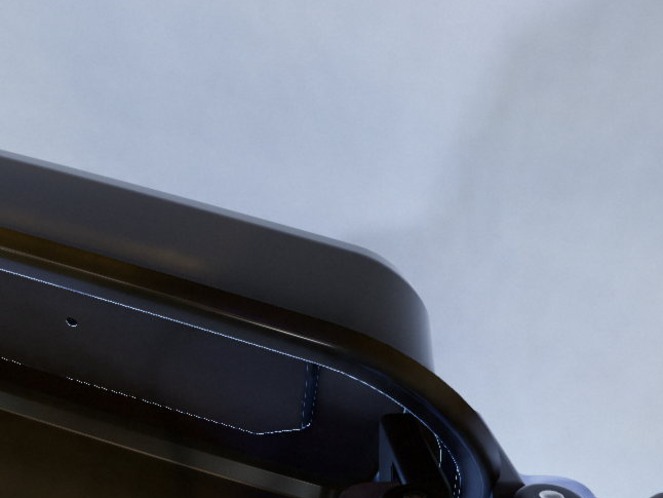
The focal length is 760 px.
Query: What's the camera's distance to the surface at (587, 39)?
Result: 174 mm.
Query: What distance is the surface at (1, 204) from the camera at?
Result: 144 mm.
Query: distance camera the surface at (373, 51)
Result: 190 mm.
Query: How much farther than the surface at (443, 6) is the surface at (193, 66) from the camera?
Result: 30 mm.
Query: What's the depth to the surface at (317, 274)?
Result: 143 mm.
Query: Camera-to-surface at (493, 203) range?
Result: 212 mm.
Query: distance between the surface at (587, 39) and the surface at (1, 204)?
Result: 131 mm.
